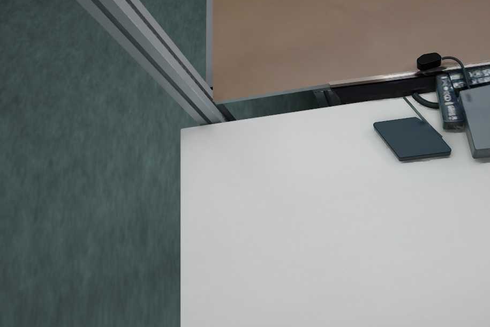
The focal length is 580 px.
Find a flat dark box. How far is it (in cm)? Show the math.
Pixel: (405, 132)
Endpoints: (409, 117), (414, 159)
Apparent span = √((414 − 409)² + (159 − 117)²) = 42 px
True span ≈ 6.5 cm
Depth = focal length × true span ÷ apparent span = 580 × 6.5 ÷ 42 = 89.8 cm
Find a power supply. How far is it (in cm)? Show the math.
Pixel: (454, 121)
Endpoints: (444, 73), (454, 129)
Apparent span = √((454 − 444)² + (129 − 73)²) = 57 px
True span ≈ 8.6 cm
Depth = focal length × true span ÷ apparent span = 580 × 8.6 ÷ 57 = 87.5 cm
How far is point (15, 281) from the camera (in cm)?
177.7
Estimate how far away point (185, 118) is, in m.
1.81
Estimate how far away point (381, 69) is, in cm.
89.3
